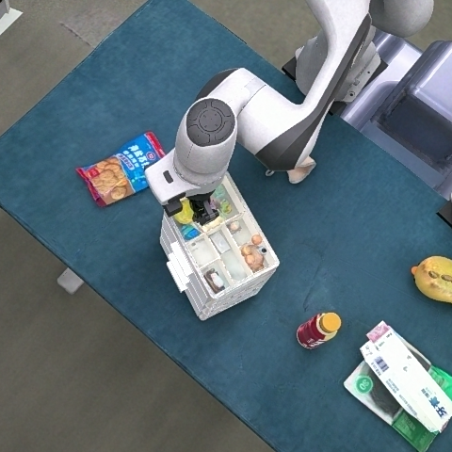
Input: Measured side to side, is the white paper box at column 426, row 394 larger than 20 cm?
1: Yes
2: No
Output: 2: No
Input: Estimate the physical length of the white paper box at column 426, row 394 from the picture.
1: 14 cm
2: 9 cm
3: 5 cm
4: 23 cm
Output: 4: 23 cm
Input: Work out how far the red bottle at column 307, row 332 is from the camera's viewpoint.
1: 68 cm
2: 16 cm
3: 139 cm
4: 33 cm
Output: 3: 139 cm
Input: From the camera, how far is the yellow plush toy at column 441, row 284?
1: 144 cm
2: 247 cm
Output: 1: 144 cm
